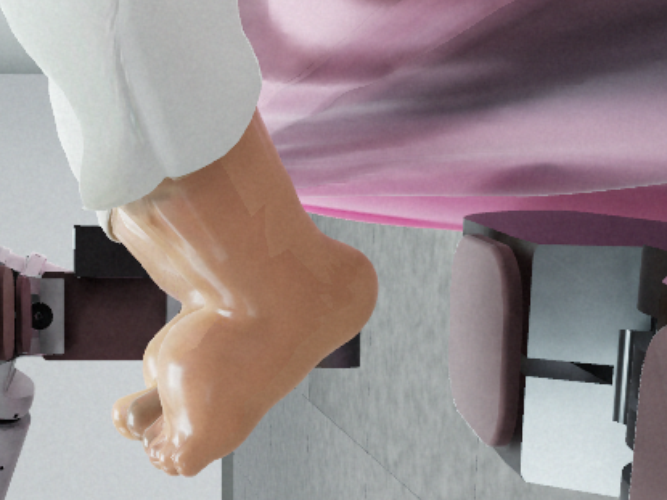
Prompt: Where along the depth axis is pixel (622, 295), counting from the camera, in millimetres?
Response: 114 mm

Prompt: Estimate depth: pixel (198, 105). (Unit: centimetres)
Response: 15 cm

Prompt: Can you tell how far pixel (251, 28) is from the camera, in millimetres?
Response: 257 mm

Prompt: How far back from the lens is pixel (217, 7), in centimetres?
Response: 15 cm

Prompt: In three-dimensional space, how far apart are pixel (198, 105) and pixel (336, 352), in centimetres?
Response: 14 cm

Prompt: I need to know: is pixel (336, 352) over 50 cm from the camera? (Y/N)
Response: N

